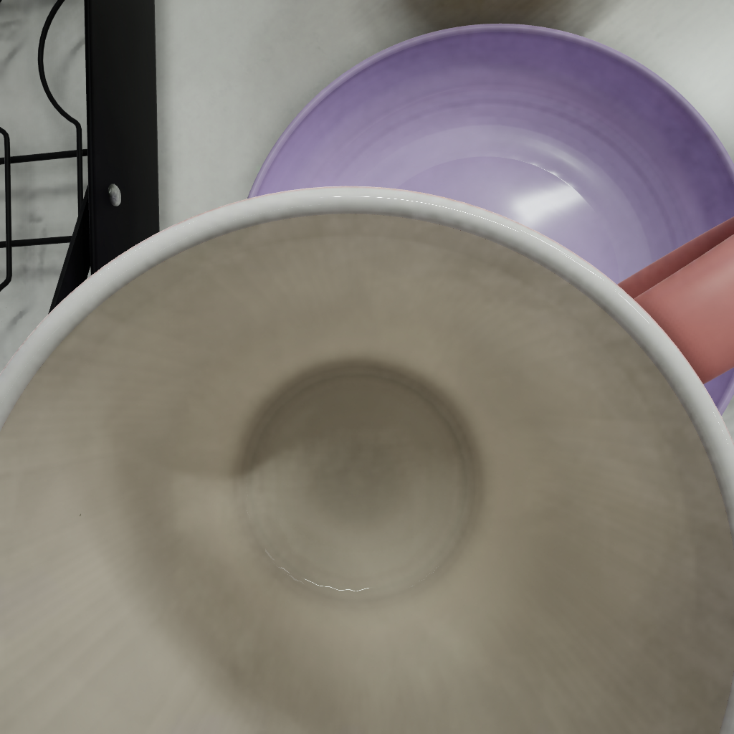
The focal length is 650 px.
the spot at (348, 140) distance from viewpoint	27.9 cm
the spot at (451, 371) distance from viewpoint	14.3 cm
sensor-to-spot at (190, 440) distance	13.1 cm
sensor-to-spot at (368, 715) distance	11.7 cm
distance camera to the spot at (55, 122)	30.9 cm
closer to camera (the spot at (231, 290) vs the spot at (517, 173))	the spot at (231, 290)
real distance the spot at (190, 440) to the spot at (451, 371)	5.7 cm
